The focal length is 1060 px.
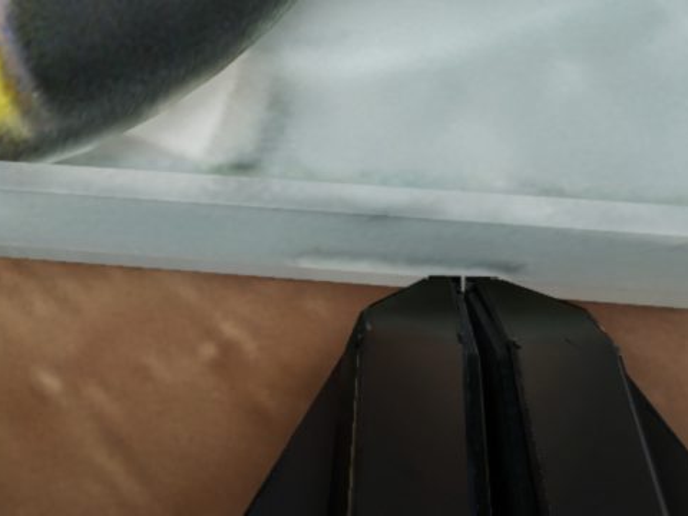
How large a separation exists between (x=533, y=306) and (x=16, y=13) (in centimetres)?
5.0

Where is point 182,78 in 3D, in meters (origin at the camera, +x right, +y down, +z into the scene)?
(-0.016, -0.017, 0.103)

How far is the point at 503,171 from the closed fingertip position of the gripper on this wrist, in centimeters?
1.5

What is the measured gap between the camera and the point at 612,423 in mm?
66

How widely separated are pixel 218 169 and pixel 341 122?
0.046 ft

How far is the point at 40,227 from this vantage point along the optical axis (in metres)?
0.104

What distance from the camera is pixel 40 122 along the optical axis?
0.096 m

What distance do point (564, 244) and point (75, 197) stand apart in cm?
4.5

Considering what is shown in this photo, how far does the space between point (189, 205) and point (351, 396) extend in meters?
0.029

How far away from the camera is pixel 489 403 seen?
0.078 meters

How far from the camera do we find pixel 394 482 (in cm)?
6.2

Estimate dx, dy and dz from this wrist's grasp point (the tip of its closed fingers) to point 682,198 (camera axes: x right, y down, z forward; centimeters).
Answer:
(2.3, -1.0, 0.3)

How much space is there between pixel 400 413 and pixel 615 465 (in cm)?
1.3

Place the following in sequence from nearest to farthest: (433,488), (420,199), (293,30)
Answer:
(433,488) < (420,199) < (293,30)

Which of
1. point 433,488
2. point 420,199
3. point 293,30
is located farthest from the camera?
point 293,30

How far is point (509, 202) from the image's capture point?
0.311 feet

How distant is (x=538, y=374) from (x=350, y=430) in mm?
13

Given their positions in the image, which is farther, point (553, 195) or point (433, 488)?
point (553, 195)

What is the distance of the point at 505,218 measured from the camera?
0.094 meters

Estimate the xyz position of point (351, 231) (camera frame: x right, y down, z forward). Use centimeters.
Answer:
(0.1, -0.2, 9.8)

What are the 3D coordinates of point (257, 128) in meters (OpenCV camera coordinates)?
(-0.009, -0.014, 0.114)

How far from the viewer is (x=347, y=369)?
3.17 inches

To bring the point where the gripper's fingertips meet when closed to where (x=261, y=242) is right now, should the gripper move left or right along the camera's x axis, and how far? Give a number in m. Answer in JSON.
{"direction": "left", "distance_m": 0.020}

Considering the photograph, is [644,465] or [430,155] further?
[430,155]

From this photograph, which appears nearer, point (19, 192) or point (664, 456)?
point (664, 456)

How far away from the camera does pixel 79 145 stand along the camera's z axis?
0.340 ft
